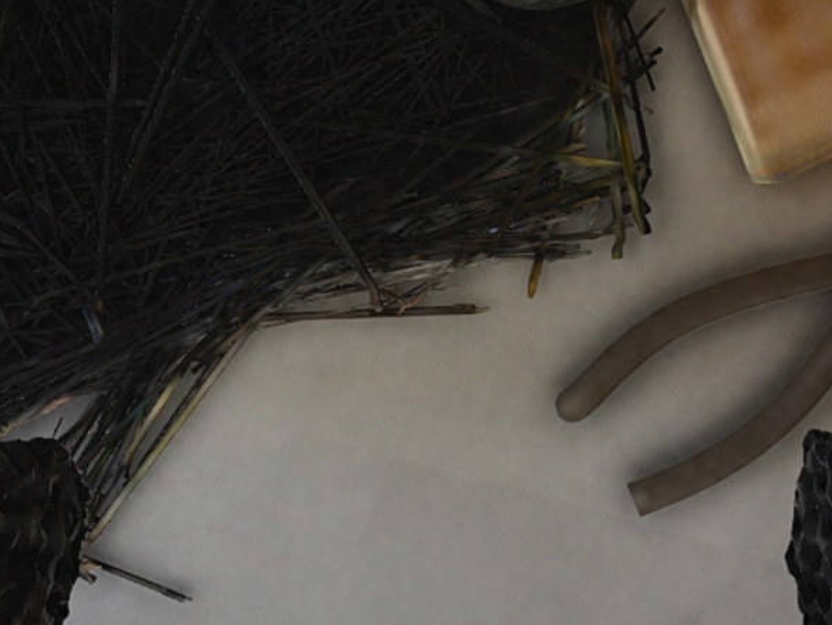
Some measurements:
The gripper must shift which way to line up with the square block, left or right?
A. right
B. left
-> A
To get my fingers lined up with point (772, 124), which way and how far do I move sideways?
A. 83mm right
B. 83mm left
-> A
how far do the fingers have to go forward to get to the square block
A. 135mm
B. 62mm
-> A
how far ahead along the gripper direction is point (772, 124)
A. 64mm
B. 17mm
C. 124mm
D. 33mm
-> C
